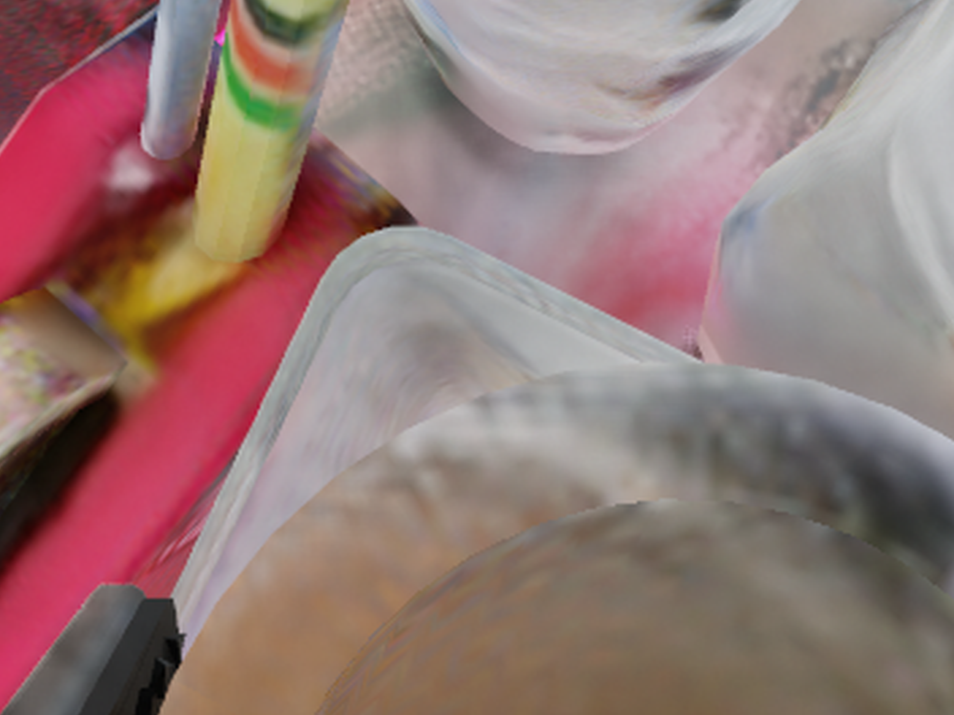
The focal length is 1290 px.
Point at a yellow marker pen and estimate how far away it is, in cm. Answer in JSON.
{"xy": [245, 209], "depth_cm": 20.6}
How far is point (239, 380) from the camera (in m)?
0.22
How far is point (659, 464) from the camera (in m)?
0.07
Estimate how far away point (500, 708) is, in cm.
7.2
